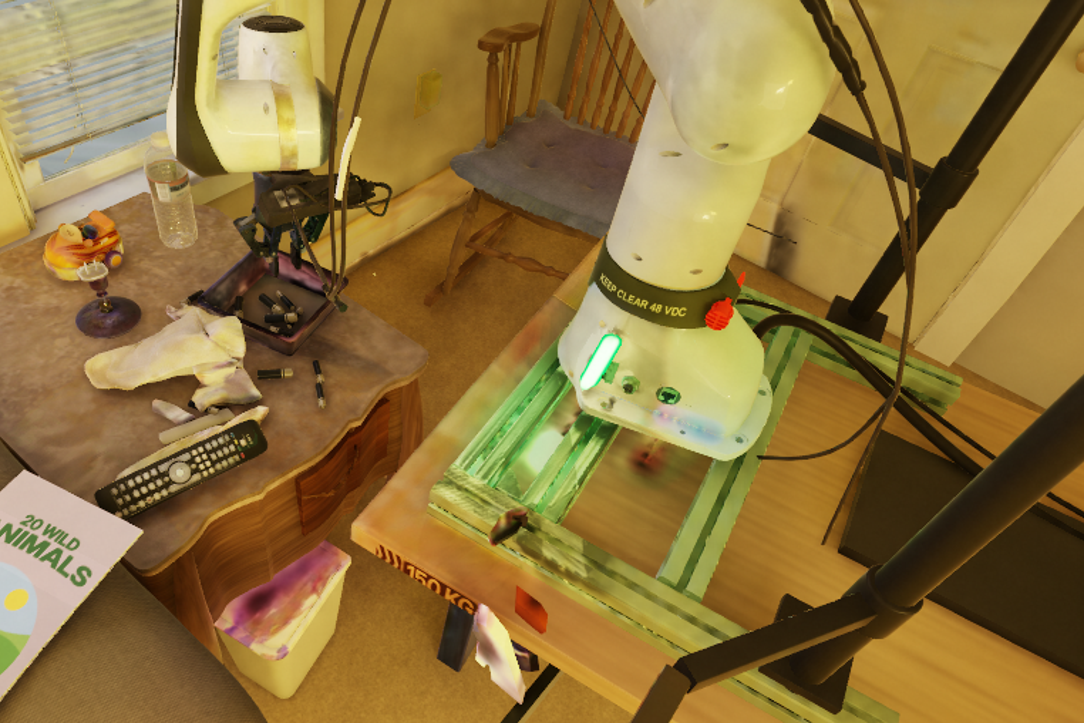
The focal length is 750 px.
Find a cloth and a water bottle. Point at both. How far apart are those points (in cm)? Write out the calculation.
Cloth: at (214, 355), depth: about 101.8 cm
Water bottle: at (178, 228), depth: about 123.5 cm
Difference across the image: about 25.7 cm
Depth difference = 123.5 - 101.8 = 21.7 cm
Total distance = sqrt(difference across the image^2 + depth difference^2) = sqrt(25.7^2 + 21.7^2) = 33.6 cm
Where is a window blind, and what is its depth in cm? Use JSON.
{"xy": [7, 41], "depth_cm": 114.3}
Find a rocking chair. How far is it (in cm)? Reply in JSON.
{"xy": [488, 41], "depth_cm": 167.2}
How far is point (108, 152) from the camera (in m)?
1.435
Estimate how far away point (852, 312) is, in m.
0.963
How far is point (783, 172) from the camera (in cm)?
221.3
